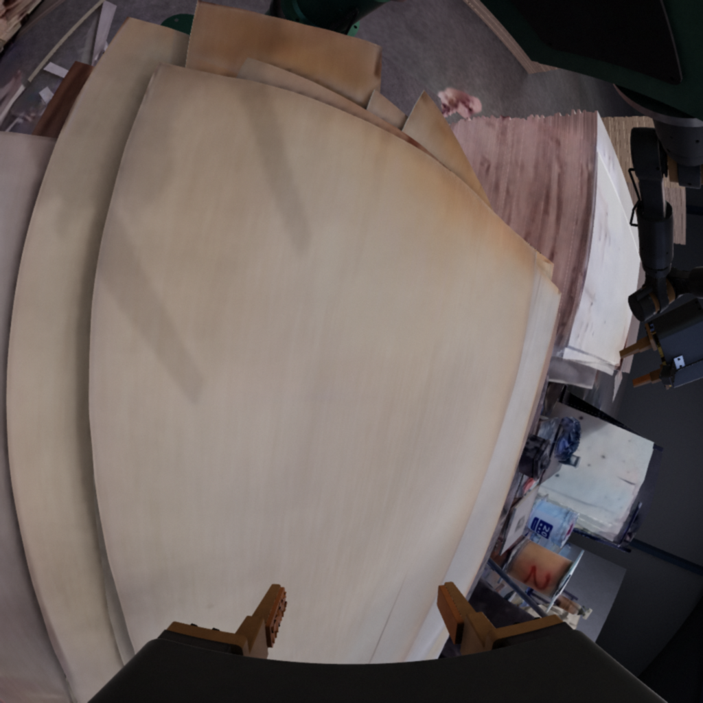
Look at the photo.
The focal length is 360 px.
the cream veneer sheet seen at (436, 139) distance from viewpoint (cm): 23.2
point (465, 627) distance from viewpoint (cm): 10.4
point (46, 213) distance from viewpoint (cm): 11.5
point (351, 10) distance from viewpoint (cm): 31.4
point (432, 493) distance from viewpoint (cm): 33.9
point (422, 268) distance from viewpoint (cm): 24.5
